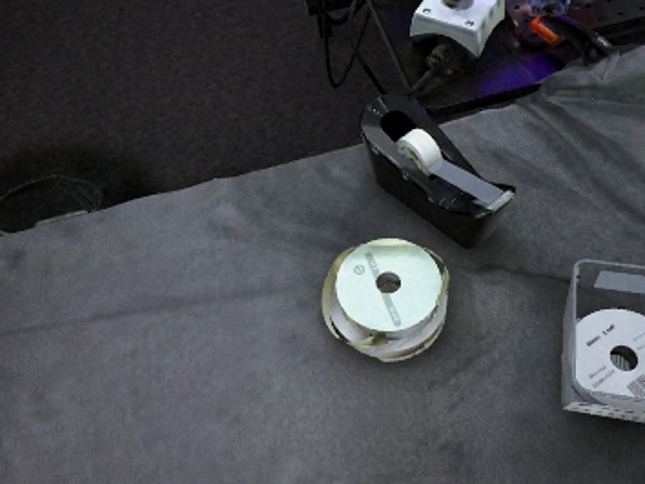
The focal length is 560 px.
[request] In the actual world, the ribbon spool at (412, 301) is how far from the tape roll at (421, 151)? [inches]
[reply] That's roughly 5.3 inches.
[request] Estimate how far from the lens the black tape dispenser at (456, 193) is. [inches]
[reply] Maybe 18.5 inches.
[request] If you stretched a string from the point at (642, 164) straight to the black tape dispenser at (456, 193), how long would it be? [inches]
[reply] roughly 7.9 inches
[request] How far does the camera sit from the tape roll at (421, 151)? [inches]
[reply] Roughly 18.7 inches.
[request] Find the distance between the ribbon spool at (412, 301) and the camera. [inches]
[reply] Somewhere near 16.7 inches.
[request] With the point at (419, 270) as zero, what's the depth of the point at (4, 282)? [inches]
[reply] Around 3.9 inches deeper.
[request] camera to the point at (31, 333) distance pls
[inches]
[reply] 19.8 inches, roughly.
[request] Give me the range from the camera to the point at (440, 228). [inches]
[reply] About 19.6 inches.
